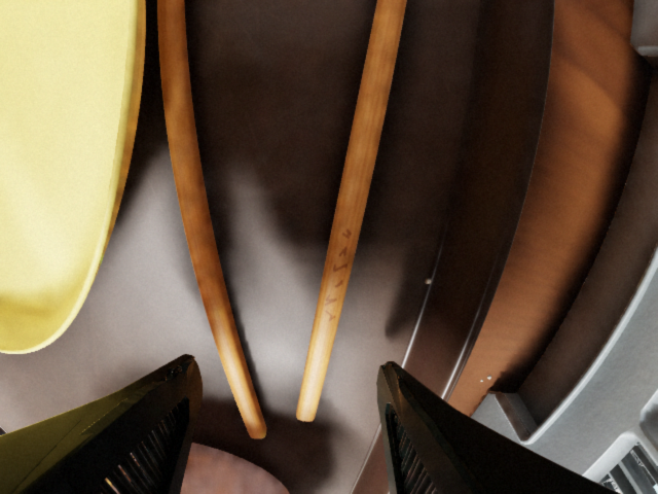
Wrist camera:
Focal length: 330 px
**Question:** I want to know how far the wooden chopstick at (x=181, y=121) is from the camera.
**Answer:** 7 cm.

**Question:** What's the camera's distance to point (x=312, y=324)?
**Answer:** 10 cm.

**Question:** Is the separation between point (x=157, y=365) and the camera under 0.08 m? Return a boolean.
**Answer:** False

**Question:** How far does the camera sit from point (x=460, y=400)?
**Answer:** 13 cm.

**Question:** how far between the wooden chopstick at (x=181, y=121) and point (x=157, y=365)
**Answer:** 9 cm.

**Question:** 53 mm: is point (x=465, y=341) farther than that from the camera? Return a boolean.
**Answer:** True

